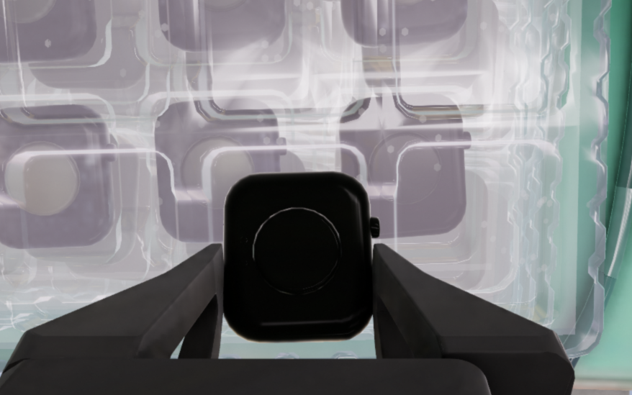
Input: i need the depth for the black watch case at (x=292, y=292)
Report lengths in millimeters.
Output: Approximately 179 mm.
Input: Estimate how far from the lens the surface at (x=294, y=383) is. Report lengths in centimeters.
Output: Roughly 10.0 cm.
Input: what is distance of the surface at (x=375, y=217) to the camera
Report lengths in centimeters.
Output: Close to 18.9 cm.
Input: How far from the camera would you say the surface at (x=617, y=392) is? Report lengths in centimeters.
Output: It's 87.6 cm away.
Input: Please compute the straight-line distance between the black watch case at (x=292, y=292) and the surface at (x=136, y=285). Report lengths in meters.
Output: The distance is about 0.052 m.
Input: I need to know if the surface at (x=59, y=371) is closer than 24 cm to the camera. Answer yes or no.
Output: Yes
